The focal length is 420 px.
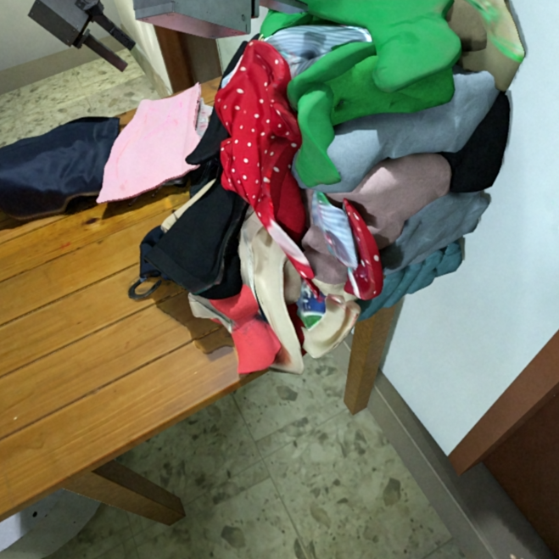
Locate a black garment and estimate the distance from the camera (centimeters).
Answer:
[190, 241], 62.5 centimeters

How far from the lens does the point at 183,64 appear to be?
7.013 ft

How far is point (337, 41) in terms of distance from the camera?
1.464ft

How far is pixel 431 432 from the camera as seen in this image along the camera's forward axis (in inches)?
45.50

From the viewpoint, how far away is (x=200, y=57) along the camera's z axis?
181.4cm

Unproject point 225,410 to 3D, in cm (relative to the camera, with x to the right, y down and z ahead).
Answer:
(-18.1, 43.2, 138.8)

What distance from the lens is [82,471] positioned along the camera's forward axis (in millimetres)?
555

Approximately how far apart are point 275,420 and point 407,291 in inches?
33.28

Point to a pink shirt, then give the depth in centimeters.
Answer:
(159,150), 85.8 centimeters

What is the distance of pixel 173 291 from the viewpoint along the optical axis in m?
0.704

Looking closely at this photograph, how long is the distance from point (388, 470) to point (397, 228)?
0.986 meters

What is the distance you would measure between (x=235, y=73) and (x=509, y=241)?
42.6cm

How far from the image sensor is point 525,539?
3.374 ft

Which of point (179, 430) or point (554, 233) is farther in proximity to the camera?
point (179, 430)

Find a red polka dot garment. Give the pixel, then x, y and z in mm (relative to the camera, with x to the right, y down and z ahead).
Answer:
[254,177], at (-29, -118, 479)

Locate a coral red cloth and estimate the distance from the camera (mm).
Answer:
(245, 325), 619 mm

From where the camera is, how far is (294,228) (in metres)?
0.483

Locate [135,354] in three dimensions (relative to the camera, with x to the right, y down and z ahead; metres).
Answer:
(-0.223, 0.115, 0.641)

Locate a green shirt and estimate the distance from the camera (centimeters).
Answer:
[394, 4], 42.8 centimeters

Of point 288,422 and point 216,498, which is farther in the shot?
point 288,422

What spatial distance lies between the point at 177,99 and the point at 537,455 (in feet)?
3.627

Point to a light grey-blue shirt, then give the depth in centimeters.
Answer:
(430, 129), 45.4 centimeters

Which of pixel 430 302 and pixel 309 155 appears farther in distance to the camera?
pixel 430 302
